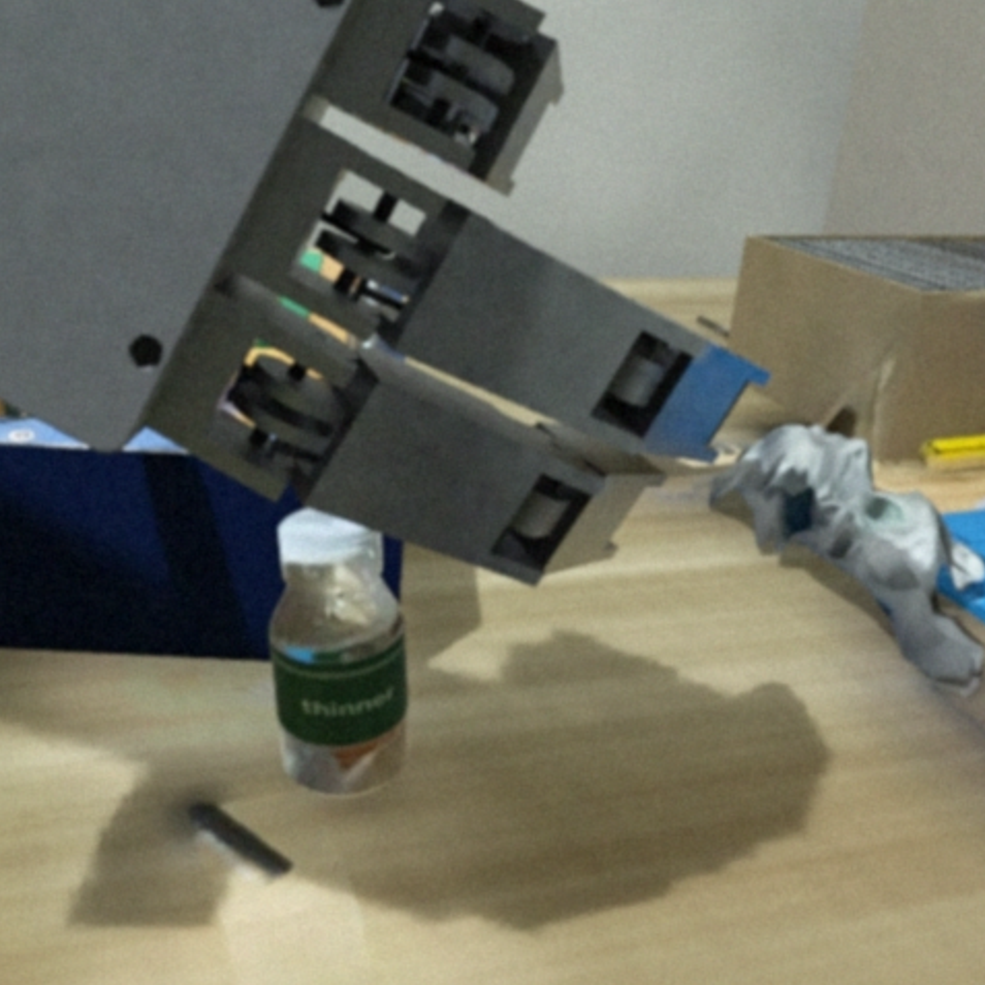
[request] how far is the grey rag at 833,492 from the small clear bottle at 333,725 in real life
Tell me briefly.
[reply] About 317 mm.
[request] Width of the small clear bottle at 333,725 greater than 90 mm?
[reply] no
